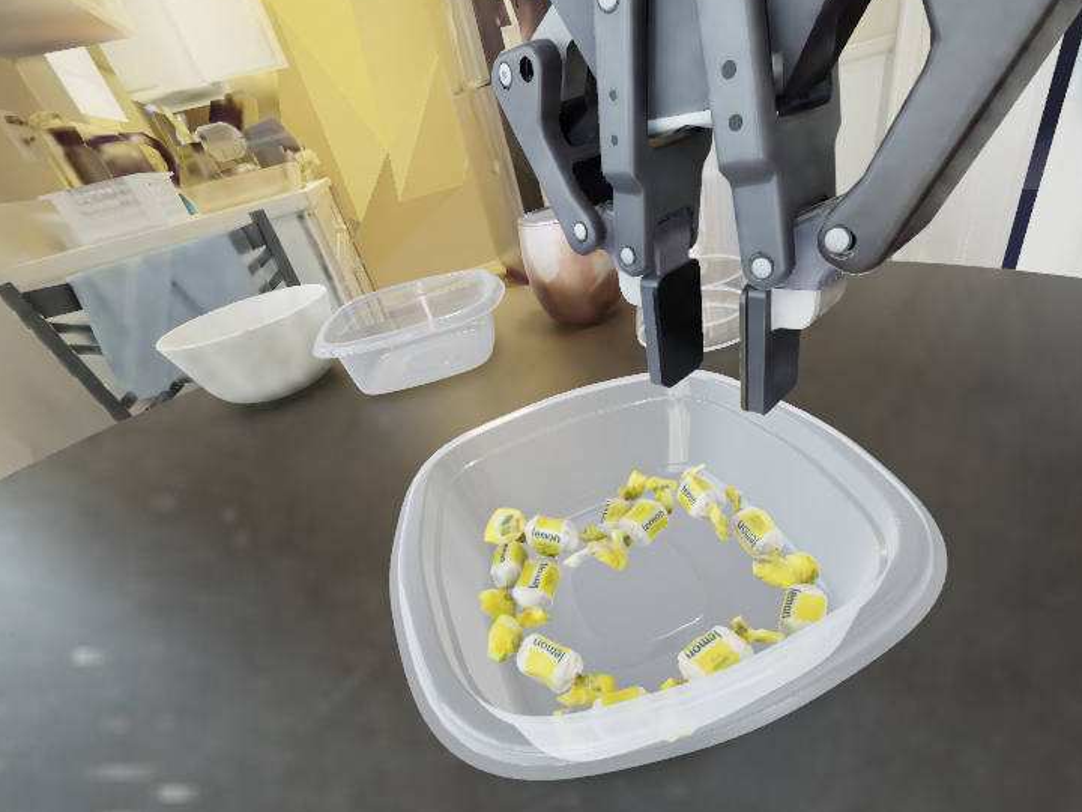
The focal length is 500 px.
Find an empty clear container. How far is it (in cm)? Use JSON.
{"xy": [406, 337], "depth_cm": 40.3}
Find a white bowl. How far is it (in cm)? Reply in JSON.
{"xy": [275, 328], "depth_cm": 44.8}
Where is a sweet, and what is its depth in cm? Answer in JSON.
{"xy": [643, 518], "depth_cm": 23.1}
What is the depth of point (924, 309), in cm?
36.7
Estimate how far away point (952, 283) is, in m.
0.392
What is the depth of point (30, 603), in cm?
30.8
